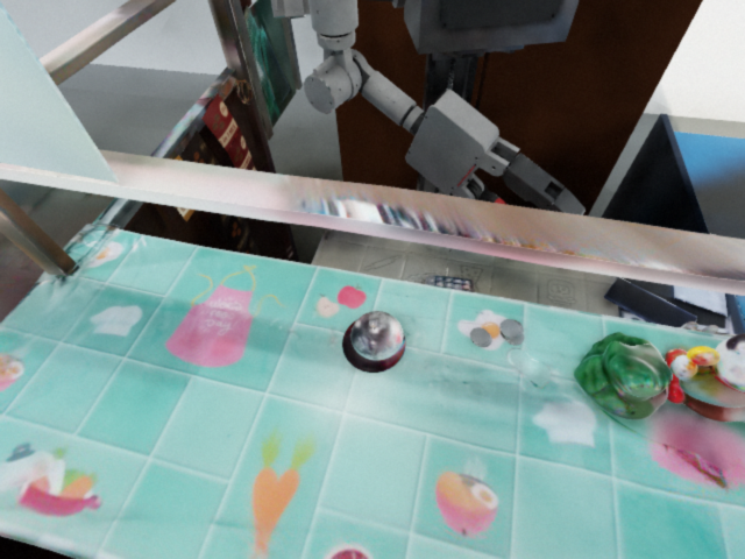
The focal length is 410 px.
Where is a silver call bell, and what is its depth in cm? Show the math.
Location: (367, 342)
Edge pixels: (345, 357), (402, 328)
Size in pixels = √((402 - 345)² + (357 - 328)²) = 64 px
Actual size ≈ 8.0 cm
Distance from the camera = focal length · actual size / size in pixels = 410 · 8.0 / 64 = 51.2 cm
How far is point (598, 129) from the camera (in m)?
1.559
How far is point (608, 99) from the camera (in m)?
1.466
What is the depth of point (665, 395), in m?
0.444
